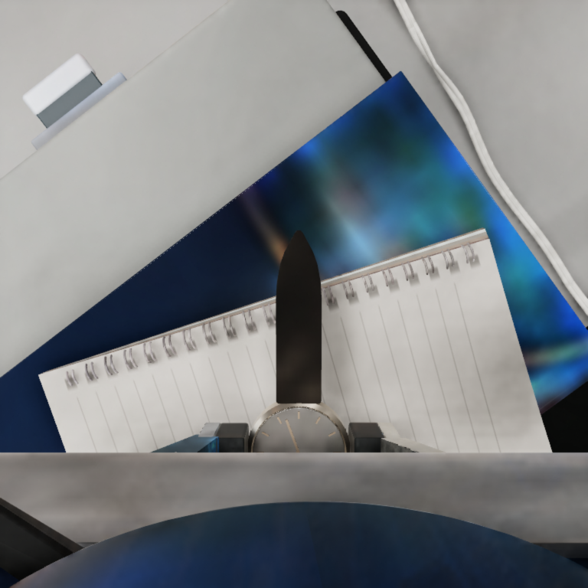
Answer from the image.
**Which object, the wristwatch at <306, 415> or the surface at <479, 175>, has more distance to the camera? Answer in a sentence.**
Comparing how far the wristwatch at <306, 415> and the surface at <479, 175> are from the camera, the farther is the surface at <479, 175>.

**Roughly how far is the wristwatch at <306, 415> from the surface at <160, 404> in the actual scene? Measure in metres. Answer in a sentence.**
The wristwatch at <306, 415> and the surface at <160, 404> sit about 0.070 metres from each other.

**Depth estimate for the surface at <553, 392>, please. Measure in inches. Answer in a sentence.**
The surface at <553, 392> has a depth from the camera of 7.8 inches.

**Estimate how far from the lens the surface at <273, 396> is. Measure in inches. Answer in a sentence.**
Seen from the camera, the surface at <273, 396> lies at a depth of 7.6 inches.

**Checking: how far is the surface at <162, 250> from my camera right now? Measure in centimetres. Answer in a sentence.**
Looking through the camera, the surface at <162, 250> is about 22.1 centimetres away.

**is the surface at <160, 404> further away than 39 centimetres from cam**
No

